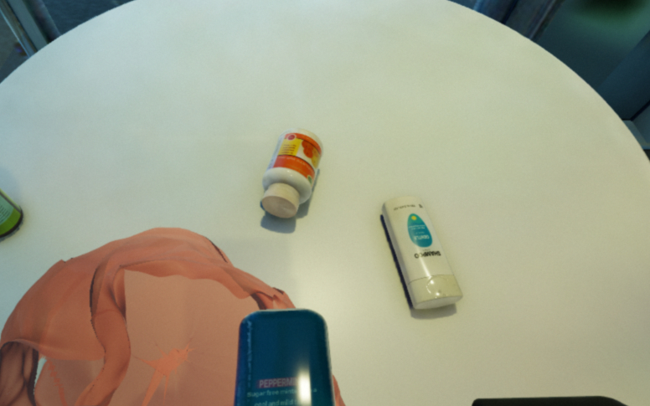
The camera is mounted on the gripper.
Q: The white shampoo bottle at <428, 249> nearer to the lens than pixel <631, 196>? Reply YES or NO.
A: YES.
Q: 10 inches: is pixel <529, 62> farther than that from the camera? Reply YES or NO.
A: YES.
Q: Can you tell me which is farther away, pixel <201, 62> or pixel <618, 251>?
A: Pixel <201, 62>.
Q: Depth reading at pixel <469, 169>?
A: About 19.2 inches.
Q: At what distance from the camera does pixel <530, 7> appear?
A: About 60.5 inches.
